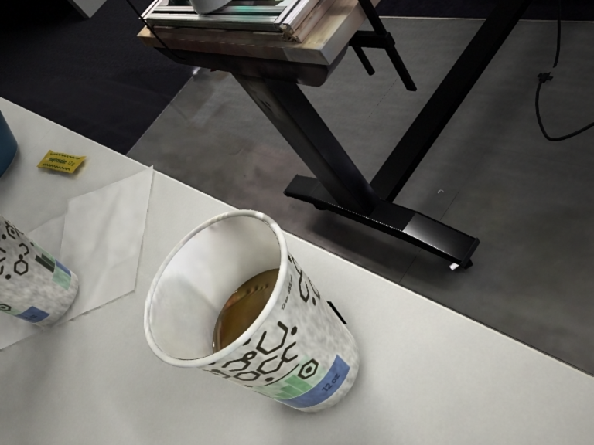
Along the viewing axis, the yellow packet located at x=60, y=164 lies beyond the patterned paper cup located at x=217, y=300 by 0.396 m.
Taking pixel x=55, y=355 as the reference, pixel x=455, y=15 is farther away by 1.378 m.
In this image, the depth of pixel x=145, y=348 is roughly 0.457 m.
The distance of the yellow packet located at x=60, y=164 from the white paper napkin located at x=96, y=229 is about 0.186 m.
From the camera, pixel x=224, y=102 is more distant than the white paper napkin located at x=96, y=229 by 1.780 m.
